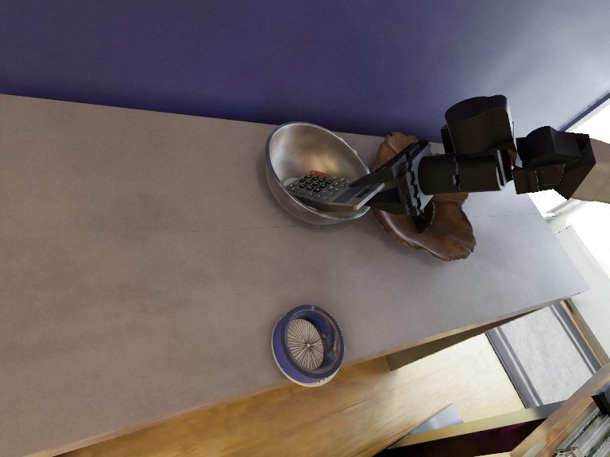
> how about the blue tape roll near column 335, row 347, is it farther than 0.3 metres from the camera
(A) No (B) Yes
(B)
> What's the range from the camera to the point at column 63, row 42?
(A) 0.321 metres (B) 0.814 metres (C) 1.295 metres (D) 0.512 metres
(D)
> Need depth of the point at column 523, row 38 from the camera.
(A) 0.836 metres (B) 1.212 metres
(A)
> depth from camera for the point at column 288, row 304
(A) 0.976 metres (B) 0.571 metres (C) 0.334 metres
(B)
